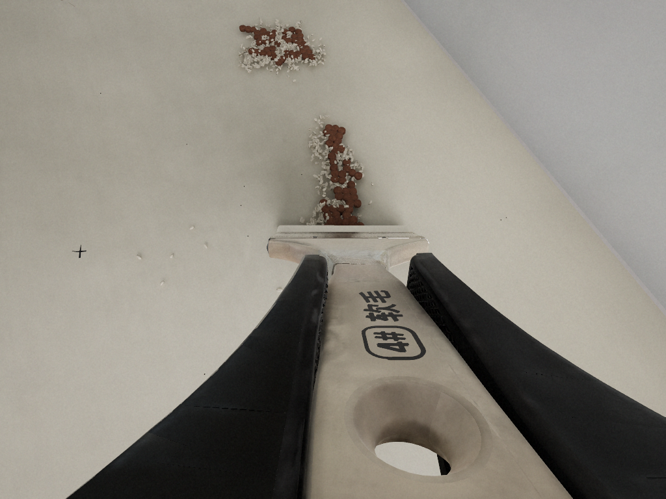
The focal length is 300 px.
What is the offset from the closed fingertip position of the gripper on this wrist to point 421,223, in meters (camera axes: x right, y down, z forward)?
(0.064, -0.031, 0.162)

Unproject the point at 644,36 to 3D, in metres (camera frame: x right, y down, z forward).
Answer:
(0.185, -0.127, 0.178)

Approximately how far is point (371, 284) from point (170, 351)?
0.186 metres

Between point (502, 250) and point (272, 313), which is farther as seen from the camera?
point (502, 250)

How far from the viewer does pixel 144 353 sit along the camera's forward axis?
0.208m

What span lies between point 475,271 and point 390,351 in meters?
0.212

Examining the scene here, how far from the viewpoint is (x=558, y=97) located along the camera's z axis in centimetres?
23.6

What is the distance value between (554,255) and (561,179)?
72 mm

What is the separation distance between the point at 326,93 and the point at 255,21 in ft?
0.423

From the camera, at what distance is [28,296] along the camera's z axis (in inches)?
8.64

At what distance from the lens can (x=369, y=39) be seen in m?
0.324

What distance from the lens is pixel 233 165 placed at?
0.264 metres

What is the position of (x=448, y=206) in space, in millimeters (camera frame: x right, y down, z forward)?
(98, -37, 255)

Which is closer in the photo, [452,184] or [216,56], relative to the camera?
[452,184]

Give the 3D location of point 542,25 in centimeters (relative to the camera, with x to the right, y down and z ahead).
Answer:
(15.8, -16.9, 22.5)

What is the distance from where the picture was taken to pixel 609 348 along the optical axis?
21.7cm

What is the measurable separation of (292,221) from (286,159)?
6.2 centimetres

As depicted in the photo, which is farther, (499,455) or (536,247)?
(536,247)

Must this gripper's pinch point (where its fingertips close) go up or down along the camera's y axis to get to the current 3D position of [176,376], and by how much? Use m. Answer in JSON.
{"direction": "down", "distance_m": 0.078}

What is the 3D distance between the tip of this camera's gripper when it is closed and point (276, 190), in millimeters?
189

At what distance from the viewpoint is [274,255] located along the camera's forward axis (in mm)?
166

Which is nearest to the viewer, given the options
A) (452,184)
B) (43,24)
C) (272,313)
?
(272,313)

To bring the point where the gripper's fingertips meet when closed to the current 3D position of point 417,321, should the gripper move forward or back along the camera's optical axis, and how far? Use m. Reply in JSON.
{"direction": "back", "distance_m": 0.026}

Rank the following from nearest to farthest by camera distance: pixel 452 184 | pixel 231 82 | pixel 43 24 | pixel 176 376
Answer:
1. pixel 176 376
2. pixel 452 184
3. pixel 231 82
4. pixel 43 24

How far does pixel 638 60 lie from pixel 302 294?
262 millimetres

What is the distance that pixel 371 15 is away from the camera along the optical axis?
0.338 m

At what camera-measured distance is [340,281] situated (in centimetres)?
8.8
